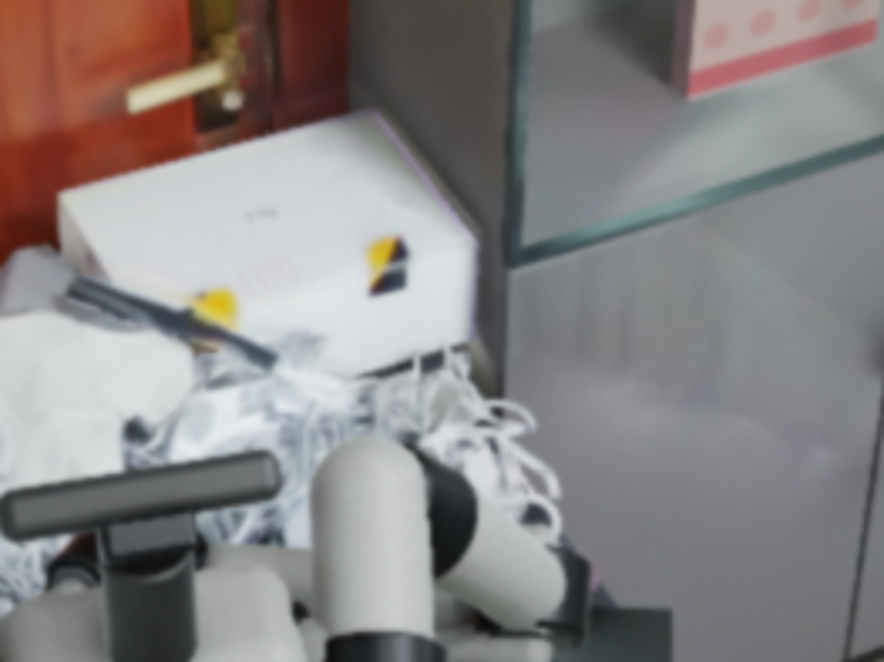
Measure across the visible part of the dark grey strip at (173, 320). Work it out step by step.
True size ≈ 20.7 cm
Opposite edges: (67, 284), (278, 356)
Apparent size = √((278 − 67)² + (356 − 284)²) = 223 px
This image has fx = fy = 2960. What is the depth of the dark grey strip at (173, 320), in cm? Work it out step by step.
Distance from the camera = focal length × true size ÷ apparent size = 2960 × 20.7 ÷ 223 = 274.8 cm
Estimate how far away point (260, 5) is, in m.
2.917
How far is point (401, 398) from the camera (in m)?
2.789
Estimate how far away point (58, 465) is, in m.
2.563
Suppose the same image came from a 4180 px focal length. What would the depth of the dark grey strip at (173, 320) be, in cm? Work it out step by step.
Distance from the camera = focal length × true size ÷ apparent size = 4180 × 20.7 ÷ 223 = 388.0 cm
